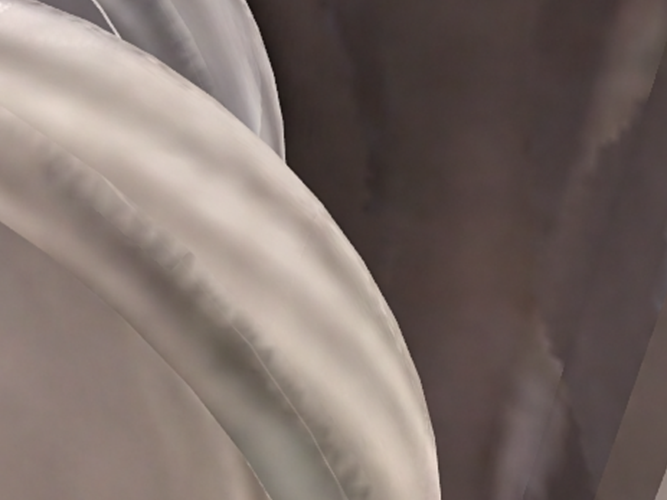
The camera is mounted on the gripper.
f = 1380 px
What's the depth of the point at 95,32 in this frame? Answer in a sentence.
Its depth is about 108 mm.
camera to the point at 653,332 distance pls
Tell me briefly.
Looks like 155 mm.
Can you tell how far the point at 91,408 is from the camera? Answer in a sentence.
It's roughly 125 mm from the lens.
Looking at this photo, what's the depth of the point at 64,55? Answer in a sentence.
I'd estimate 98 mm.
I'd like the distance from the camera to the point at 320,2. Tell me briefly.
Estimated at 164 mm.
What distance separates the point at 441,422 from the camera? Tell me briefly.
Looks like 186 mm.
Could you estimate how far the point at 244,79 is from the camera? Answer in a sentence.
The point at 244,79 sits about 148 mm away.
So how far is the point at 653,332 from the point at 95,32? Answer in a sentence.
My estimate is 77 mm.
